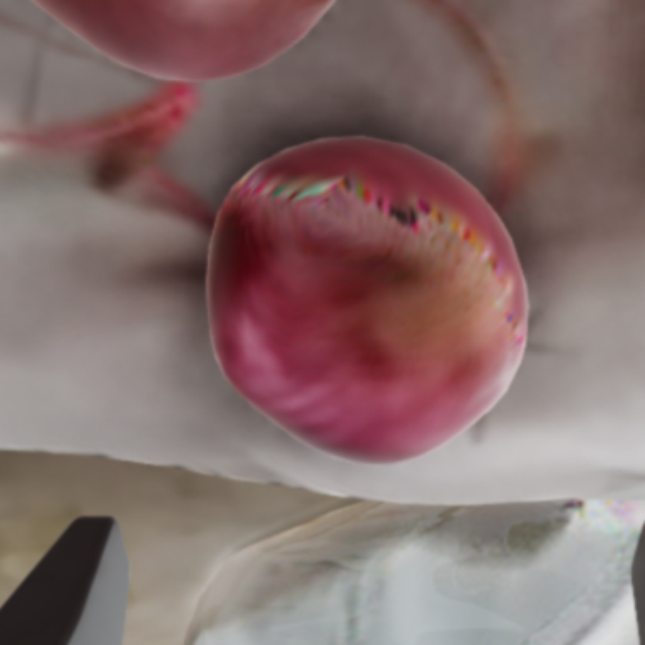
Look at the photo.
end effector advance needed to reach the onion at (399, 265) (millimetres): 28
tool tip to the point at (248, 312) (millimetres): 31
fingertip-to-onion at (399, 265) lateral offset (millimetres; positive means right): 2
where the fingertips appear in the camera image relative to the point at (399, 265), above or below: below
